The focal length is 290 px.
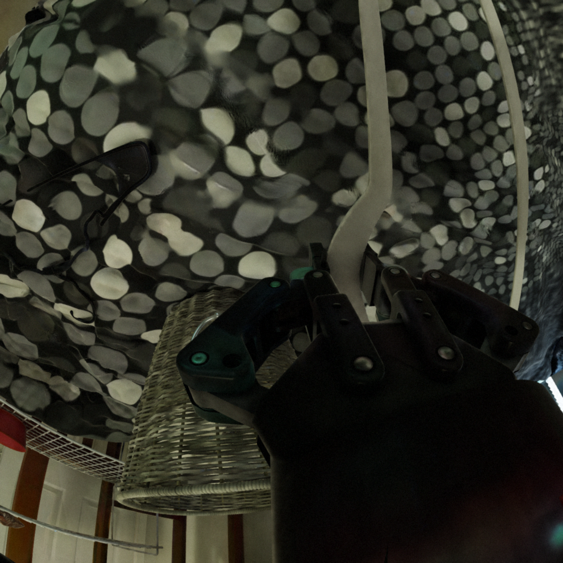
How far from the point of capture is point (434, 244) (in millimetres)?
339

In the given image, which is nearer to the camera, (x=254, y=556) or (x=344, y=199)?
(x=344, y=199)

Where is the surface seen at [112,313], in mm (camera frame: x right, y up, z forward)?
(-261, -49, 393)

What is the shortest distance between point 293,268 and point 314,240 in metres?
0.049

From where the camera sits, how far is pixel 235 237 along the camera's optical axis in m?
0.314

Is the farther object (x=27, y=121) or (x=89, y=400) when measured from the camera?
(x=89, y=400)

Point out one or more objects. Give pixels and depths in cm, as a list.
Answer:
- long pale strip (348, 251): 14.5 cm
- polka dot duvet (54, 382): 52.0 cm
- white wire shelf rack (62, 436): 39.6 cm

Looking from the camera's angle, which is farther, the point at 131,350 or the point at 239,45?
the point at 131,350

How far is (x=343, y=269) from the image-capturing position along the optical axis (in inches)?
5.92

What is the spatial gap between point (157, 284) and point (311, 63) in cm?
33.2

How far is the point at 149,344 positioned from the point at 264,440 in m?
0.467

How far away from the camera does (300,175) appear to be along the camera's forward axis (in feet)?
0.909

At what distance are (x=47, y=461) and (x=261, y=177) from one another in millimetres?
979

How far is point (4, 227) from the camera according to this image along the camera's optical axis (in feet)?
0.906

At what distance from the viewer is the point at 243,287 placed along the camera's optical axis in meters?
0.392

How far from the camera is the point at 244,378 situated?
0.078 m

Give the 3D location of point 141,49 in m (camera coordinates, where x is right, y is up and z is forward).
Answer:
(-0.125, 0.208, 0.178)

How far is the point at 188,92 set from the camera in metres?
0.214
